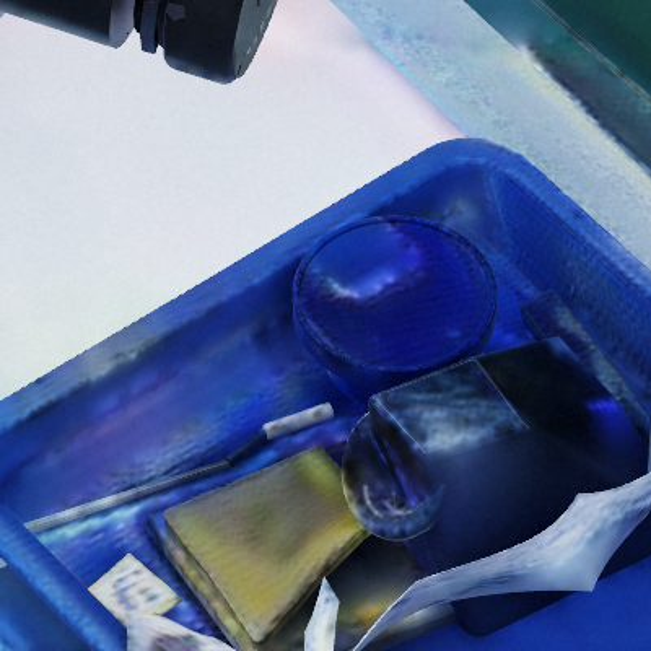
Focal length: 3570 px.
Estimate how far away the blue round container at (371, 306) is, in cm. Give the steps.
Real size ~ 6.9 cm
Edge pixels: (299, 339), (484, 257)
Apparent size = sqrt((484 - 299)**2 + (339 - 257)**2) = 202 px
Depth = focal length * real size / apparent size = 3570 * 6.9 / 202 = 121.9 cm
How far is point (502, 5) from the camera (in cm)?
130.9
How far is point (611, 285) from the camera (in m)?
1.197
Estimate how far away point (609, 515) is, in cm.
110.0
